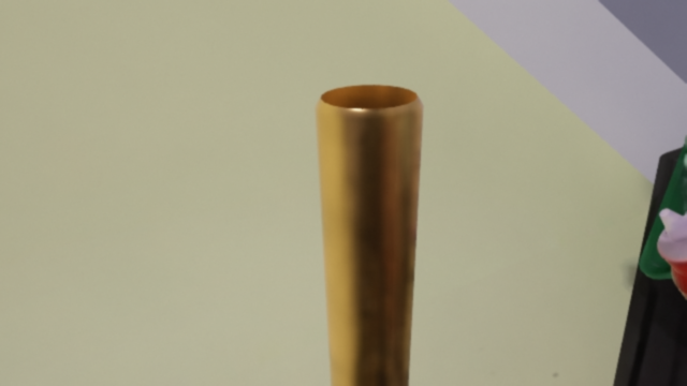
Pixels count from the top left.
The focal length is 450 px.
camera distance difference pixel (655, 251) vs pixel (327, 293) - 32.4 cm
Euclidean pixel (655, 251)–the brass torch nozzle at (357, 243) - 42.8 cm
further back: the brass torch nozzle at (357, 243) or pixel (686, 238) - pixel (686, 238)
pixel (388, 109) depth (from camera) - 4.6 cm
camera range to pixel (684, 276) - 27.3 cm
